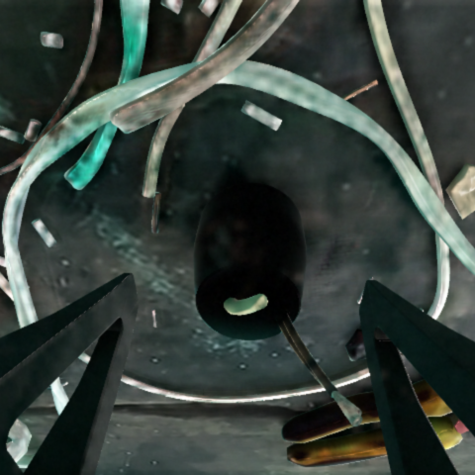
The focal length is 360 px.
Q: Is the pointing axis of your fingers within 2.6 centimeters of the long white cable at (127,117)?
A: no
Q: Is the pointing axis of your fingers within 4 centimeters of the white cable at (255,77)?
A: no
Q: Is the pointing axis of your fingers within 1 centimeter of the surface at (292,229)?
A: no
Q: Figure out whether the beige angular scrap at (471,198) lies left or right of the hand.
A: Looks like right.
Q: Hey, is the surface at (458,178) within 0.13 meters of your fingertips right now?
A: yes
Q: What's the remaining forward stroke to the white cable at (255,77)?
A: About 17 millimeters, forward only.
